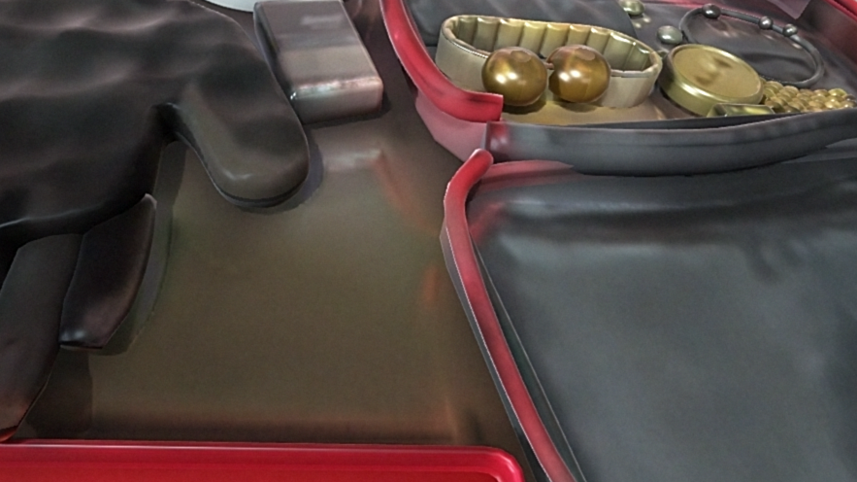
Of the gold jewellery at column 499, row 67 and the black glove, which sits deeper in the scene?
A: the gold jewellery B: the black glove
A
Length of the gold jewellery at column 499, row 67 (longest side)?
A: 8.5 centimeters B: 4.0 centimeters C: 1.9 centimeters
A
